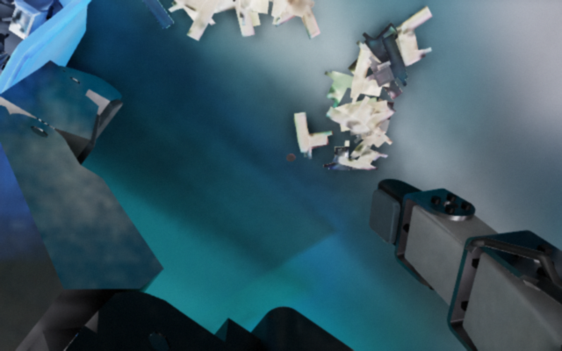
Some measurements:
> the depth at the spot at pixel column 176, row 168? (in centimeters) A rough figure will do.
21 cm.
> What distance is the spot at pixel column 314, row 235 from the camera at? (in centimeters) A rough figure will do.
24 cm.
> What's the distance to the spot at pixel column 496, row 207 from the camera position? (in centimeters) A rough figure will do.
23 cm.
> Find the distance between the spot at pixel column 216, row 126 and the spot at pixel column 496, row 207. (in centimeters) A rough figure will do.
17 cm.
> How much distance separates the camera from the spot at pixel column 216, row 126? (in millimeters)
201 mm.
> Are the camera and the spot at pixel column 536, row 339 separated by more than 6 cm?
Yes.
